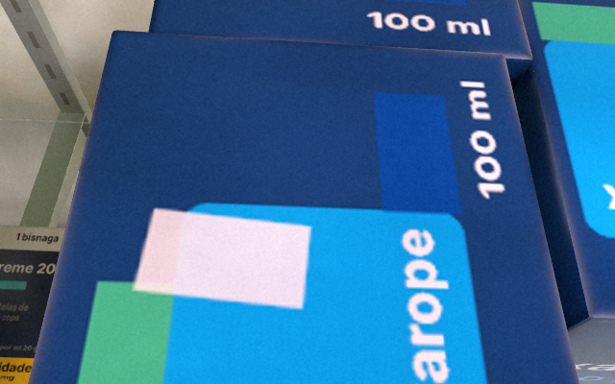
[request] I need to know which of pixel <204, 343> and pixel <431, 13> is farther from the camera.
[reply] Pixel <431, 13>
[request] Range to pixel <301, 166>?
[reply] 75 millimeters
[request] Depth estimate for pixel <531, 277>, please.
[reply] 70 millimeters
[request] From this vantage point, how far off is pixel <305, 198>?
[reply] 73 millimeters
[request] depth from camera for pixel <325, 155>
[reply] 77 millimeters
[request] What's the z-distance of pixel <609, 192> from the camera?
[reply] 79 millimeters
